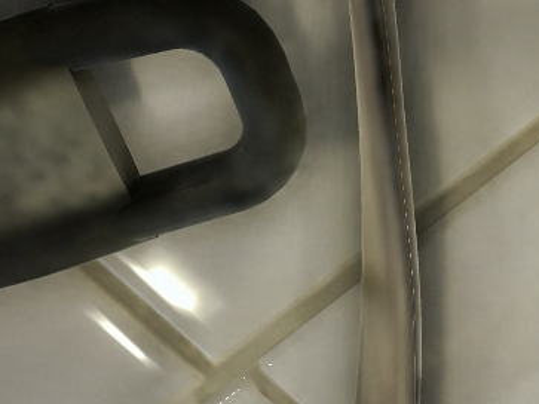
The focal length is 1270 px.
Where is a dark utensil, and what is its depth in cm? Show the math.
Pixel: (34, 173)
Edge pixels: (26, 10), (102, 256)
Size in pixels = √((102 - 26)² + (256 - 10)²) = 257 px
Actual size ≈ 2.7 cm
Depth = focal length × actual size / size in pixels = 1270 × 2.7 / 257 = 13.3 cm
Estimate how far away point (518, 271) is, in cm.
16.5
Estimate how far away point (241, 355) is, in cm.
17.2
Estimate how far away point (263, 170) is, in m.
0.13
